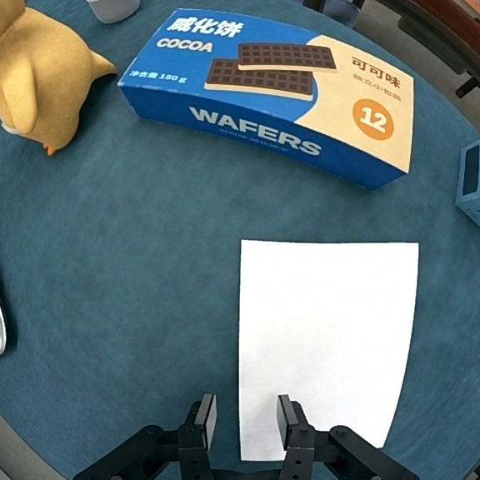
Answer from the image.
- What's the planar correction from the current tool axis to point [343, 417] in cm? Leave out the unit. Count left and down as positive.
= -8.5, +4.0
- What left/right and up/down correction puts point [383, 192] dead ahead of the jaws in cm? Leave out the unit. Use signs: + is left and down.
= -11.3, -15.4
- Gripper needs to face point [317, 349]. What's the shift across and up/down in cm? Leave out the unit. Positive means left and down.
= -5.3, -3.3
- remaining gripper advance to point [317, 349] in cm? Leave out the unit.
= 2.9
- From the fingertips, how far forward (along the gripper axis) is point [343, 417] in cm? Leave out the unit.
= 3.1
